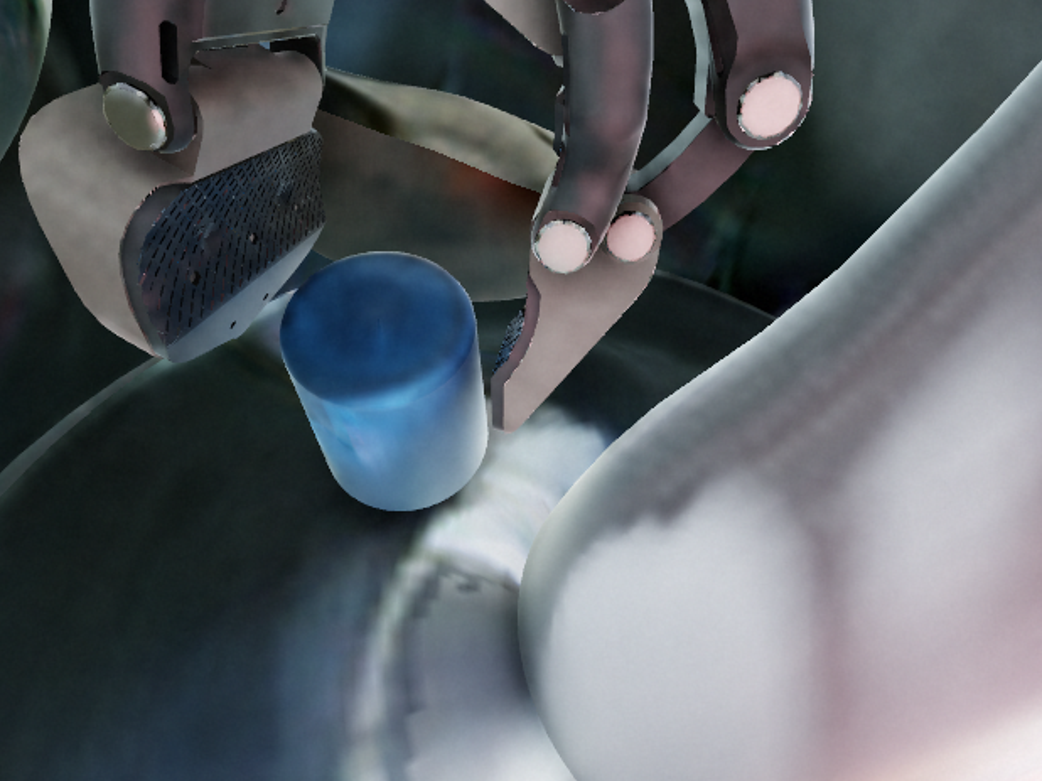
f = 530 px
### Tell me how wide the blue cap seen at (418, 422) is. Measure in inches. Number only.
1.5

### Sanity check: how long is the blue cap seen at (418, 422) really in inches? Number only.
2.6

